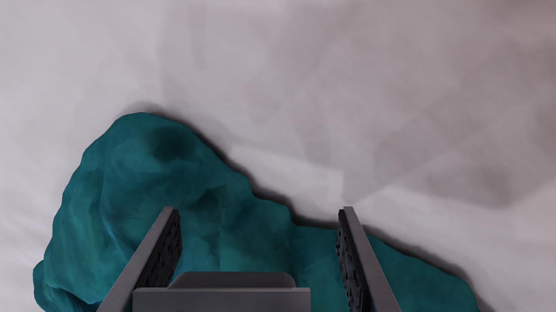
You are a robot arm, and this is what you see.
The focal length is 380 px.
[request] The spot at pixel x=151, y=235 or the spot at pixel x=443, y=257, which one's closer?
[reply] spot at pixel x=151, y=235
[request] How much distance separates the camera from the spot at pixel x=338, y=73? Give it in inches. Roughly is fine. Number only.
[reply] 7
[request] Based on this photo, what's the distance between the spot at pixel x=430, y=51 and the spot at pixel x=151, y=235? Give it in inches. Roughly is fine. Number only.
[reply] 5
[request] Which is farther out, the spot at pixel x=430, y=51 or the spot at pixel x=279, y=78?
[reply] spot at pixel x=279, y=78
